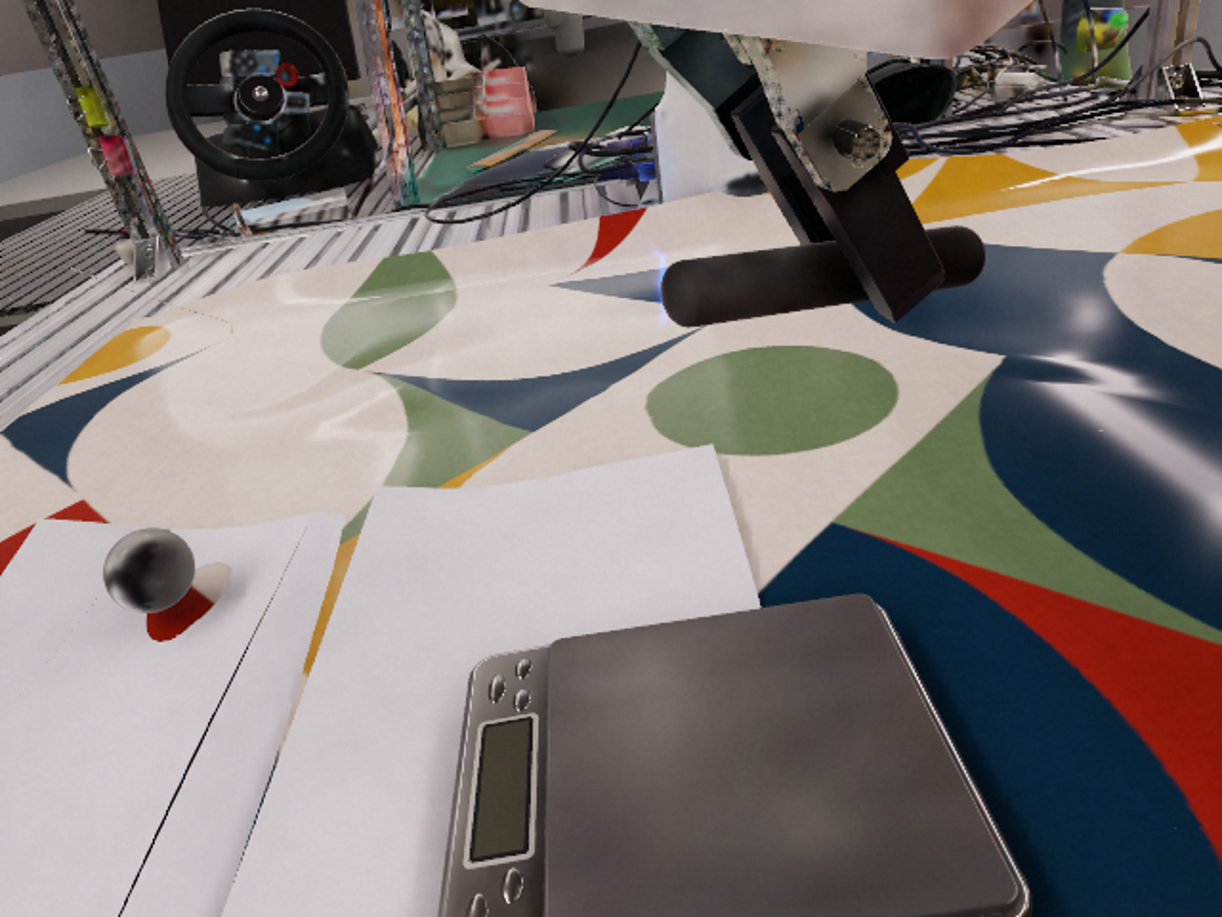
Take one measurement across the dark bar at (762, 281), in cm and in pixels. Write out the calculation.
True size ≈ 1.5 cm
Edges: (758, 250), (767, 315)
Size in pixels = √((767 − 758)² + (315 − 250)²) = 66 px
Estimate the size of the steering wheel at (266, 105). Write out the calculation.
True size ≈ 25.4 cm
Edges: (177, 136), (347, 78)
Size in pixels = √((347 − 177)² + (136 − 78)²) = 180 px
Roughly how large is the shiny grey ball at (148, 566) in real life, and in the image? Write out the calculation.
True size ≈ 3.2 cm
Edges: (148, 527), (148, 613)
Size in pixels = 613 − 527 = 86 px
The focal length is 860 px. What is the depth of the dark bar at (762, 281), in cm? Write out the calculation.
Depth = focal length × true size / size in pixels = 860 × 1.5 / 66 = 19.5 cm
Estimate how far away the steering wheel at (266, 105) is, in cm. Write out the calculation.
Depth = focal length × true size / size in pixels = 860 × 25.4 / 180 = 121.4 cm
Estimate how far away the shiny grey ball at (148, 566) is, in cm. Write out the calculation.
Depth = focal length × true size / size in pixels = 860 × 3.2 / 86 = 32.0 cm
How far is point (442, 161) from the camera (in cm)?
146.6
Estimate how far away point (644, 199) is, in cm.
77.0
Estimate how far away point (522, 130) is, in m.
1.614
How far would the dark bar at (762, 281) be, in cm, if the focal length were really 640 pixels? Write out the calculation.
Depth = focal length × true size / size in pixels = 640 × 1.5 / 66 = 14.5 cm
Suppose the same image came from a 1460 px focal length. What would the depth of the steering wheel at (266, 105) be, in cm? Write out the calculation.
Depth = focal length × true size / size in pixels = 1460 × 25.4 / 180 = 206.0 cm
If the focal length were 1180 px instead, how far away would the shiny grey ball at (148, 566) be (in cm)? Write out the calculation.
Depth = focal length × true size / size in pixels = 1180 × 3.2 / 86 = 43.9 cm
